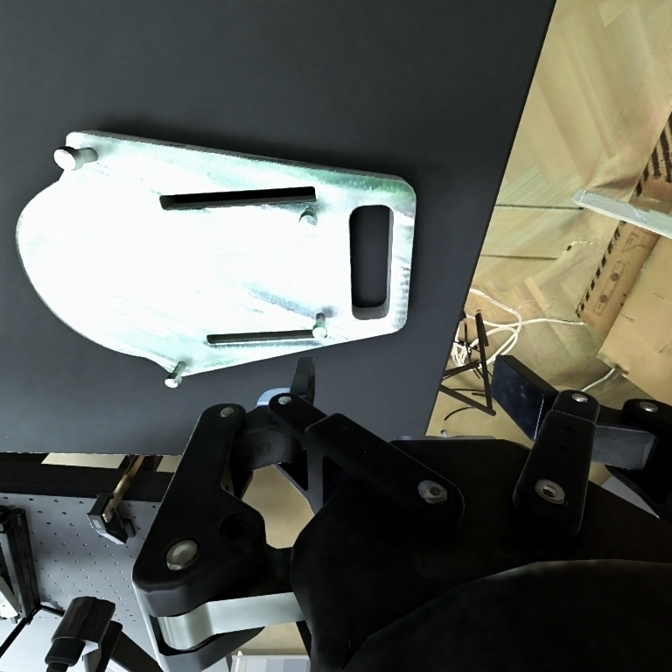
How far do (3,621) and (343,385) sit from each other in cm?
98.4

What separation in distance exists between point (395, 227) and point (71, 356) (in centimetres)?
31.6

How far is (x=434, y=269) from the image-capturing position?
262mm

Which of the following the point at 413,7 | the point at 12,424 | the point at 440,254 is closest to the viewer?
the point at 413,7

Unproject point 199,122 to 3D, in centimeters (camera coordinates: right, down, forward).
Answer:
(-8.5, -13.4, 20.5)

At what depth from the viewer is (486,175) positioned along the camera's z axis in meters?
0.224

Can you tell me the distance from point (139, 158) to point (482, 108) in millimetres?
212

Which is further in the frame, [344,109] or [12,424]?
[12,424]

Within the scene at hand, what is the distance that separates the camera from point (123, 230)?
0.219 m

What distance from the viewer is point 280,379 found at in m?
0.325

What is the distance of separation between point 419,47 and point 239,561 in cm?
25.1

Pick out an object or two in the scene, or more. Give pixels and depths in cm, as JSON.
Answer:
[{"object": "flat plate", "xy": [241, 251], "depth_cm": 22.9}]

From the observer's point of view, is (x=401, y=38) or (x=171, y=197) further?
(x=171, y=197)

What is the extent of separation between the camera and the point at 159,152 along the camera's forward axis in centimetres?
19.4

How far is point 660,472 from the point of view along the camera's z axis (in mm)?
108

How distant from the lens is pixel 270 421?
0.109 metres

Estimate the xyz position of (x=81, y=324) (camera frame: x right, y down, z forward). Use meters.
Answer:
(-0.204, -0.009, 0.261)

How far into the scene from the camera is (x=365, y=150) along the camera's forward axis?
0.215 metres
